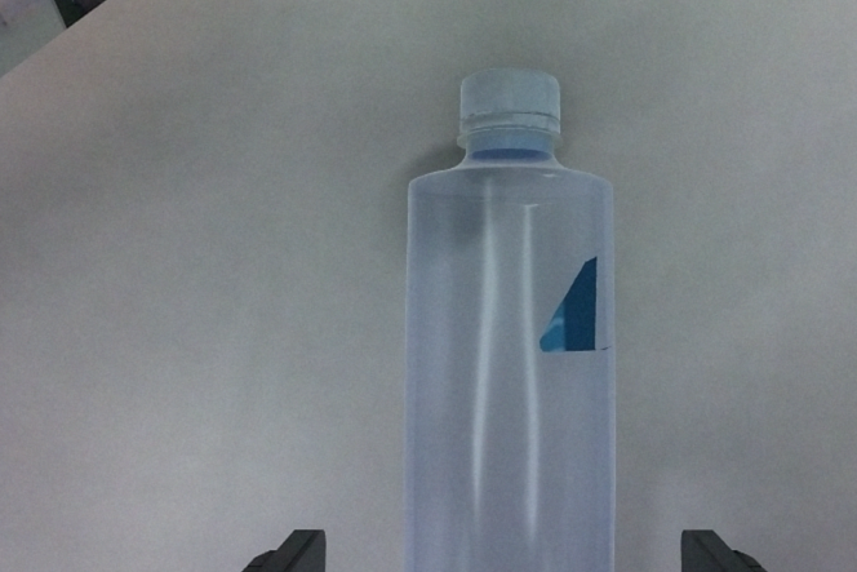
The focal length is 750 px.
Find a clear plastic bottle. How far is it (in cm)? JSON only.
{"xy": [479, 518], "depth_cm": 19.3}
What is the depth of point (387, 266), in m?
0.26
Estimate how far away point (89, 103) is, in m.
0.27
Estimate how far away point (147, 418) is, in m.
0.26
